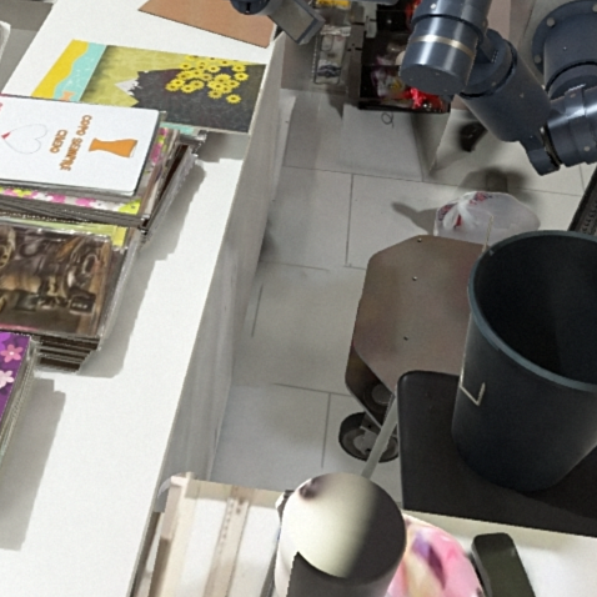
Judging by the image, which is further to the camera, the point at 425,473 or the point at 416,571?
the point at 425,473

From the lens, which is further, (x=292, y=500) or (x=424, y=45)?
(x=424, y=45)

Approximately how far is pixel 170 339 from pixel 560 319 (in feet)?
2.113

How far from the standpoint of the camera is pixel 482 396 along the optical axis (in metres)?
1.296

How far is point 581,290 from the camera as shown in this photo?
1391 millimetres

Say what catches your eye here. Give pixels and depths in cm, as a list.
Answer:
- white poster (89, 139): 126.5 cm

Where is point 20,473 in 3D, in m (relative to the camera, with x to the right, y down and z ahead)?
(-0.331, 0.210, 0.997)

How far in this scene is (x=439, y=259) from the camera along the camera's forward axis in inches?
87.18

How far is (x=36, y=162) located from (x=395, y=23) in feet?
6.980

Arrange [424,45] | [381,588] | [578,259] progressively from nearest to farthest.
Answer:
[381,588]
[424,45]
[578,259]

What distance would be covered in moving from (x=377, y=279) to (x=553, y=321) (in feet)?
2.436

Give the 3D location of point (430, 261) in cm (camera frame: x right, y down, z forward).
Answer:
(32.1, -9.1, 220.5)

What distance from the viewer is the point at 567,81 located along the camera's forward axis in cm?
122.3

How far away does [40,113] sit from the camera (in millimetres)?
1299

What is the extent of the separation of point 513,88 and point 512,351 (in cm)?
33.6

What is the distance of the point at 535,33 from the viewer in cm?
135.0

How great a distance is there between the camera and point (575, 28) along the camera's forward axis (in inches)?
50.94

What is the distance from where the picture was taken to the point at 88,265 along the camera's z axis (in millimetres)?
1140
